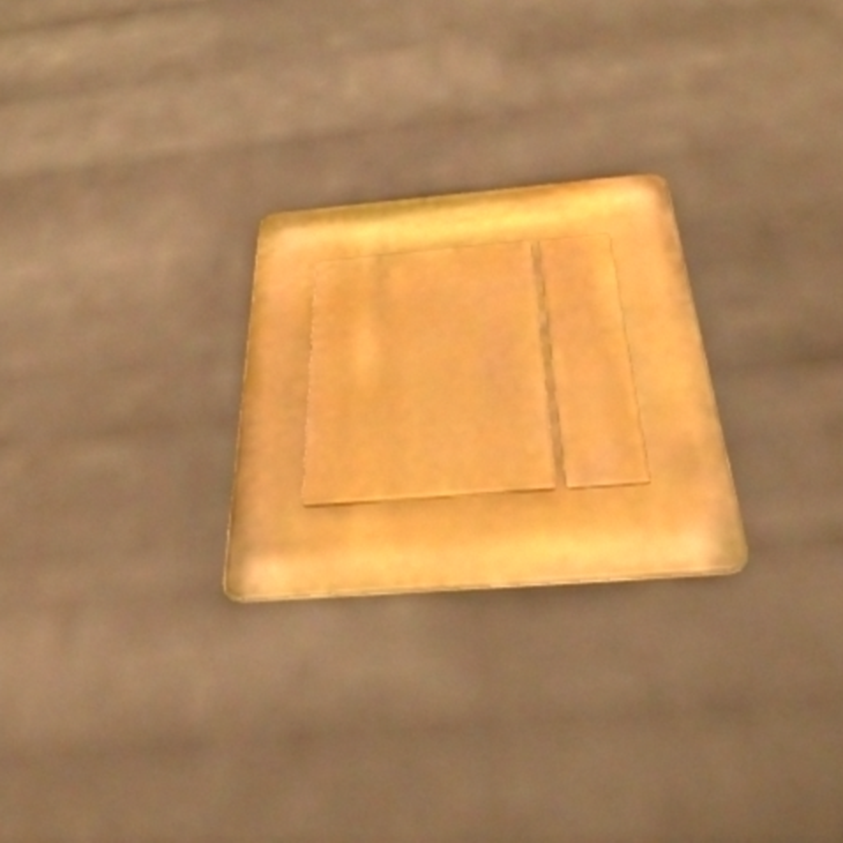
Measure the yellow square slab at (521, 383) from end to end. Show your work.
True size: about 12.1 cm
Edge pixels: (241, 400), (708, 373)
Size in the image = sqrt((708 - 241)^2 + (400 - 373)^2) = 468 px
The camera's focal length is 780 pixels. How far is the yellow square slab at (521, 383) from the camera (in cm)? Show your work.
Depth = focal length * true size / size in the image = 780 * 12.1 / 468 = 20.2 cm
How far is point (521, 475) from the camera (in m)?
0.187
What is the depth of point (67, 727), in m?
0.177
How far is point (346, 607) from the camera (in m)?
0.183
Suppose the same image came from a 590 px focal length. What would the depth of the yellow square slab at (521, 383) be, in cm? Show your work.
Depth = focal length * true size / size in the image = 590 * 12.1 / 468 = 15.3 cm
